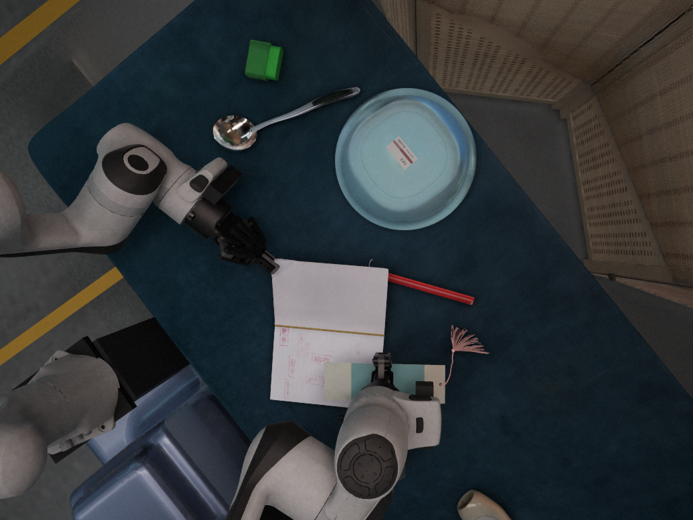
Give the depth of the bookmark seen at x=405, y=374 relative to the camera.
A. 250 mm
B. 992 mm
C. 498 mm
Answer: B
Along the viewing direction, how far away is the green block seen at x=269, y=61?
A. 1044 mm
B. 2093 mm
Answer: A
Checking: how far is the spot at pixel x=237, y=301 from my camera right now?
A. 685 mm
B. 1114 mm
C. 421 mm
D. 1814 mm
Answer: B
Is the camera more than 620 mm away from the spot at pixel x=158, y=457?
A. Yes
B. No
Answer: A
Along the viewing direction, how far away is the spot at pixel x=440, y=21?
A. 593 mm
B. 281 mm
C. 1252 mm
D. 2645 mm
Answer: C
camera to the spot at pixel x=393, y=159 distance pls
A. 974 mm
B. 207 mm
C. 449 mm
Answer: A
Tell me the distance from the viewpoint to the spot at pixel x=376, y=517.
A. 708 mm
B. 1282 mm
Answer: A
From where this photo was taken, how far away is the spot at pixel x=562, y=250?
A. 2099 mm
B. 1036 mm
Answer: B
